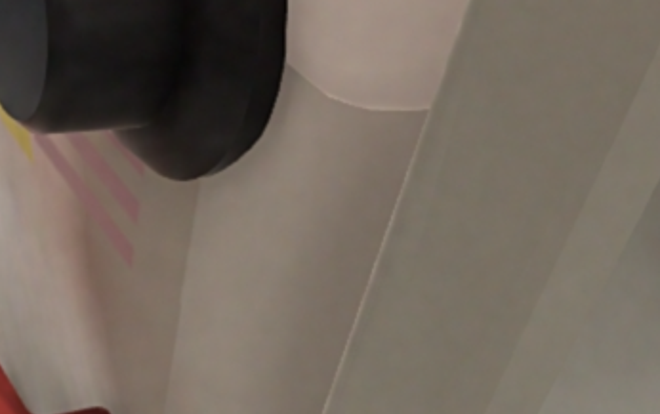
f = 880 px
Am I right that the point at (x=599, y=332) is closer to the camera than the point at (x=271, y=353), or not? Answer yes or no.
Yes
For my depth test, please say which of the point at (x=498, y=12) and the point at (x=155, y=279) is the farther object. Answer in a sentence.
Between the point at (x=498, y=12) and the point at (x=155, y=279), the more distant from the lens is the point at (x=155, y=279).
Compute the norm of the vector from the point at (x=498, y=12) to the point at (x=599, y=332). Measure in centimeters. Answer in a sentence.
distance from the point at (x=498, y=12) to the point at (x=599, y=332) is roughly 2.9 cm
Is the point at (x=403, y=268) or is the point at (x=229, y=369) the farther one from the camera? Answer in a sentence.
Ranking the point at (x=403, y=268) and the point at (x=229, y=369) by depth, the farther comes out as the point at (x=229, y=369).
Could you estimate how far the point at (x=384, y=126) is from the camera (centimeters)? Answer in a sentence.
From the lens, the point at (x=384, y=126) is about 10.7 cm away.
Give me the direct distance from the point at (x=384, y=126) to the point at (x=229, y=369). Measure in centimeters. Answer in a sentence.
The straight-line distance between the point at (x=384, y=126) and the point at (x=229, y=369) is 4.3 cm.
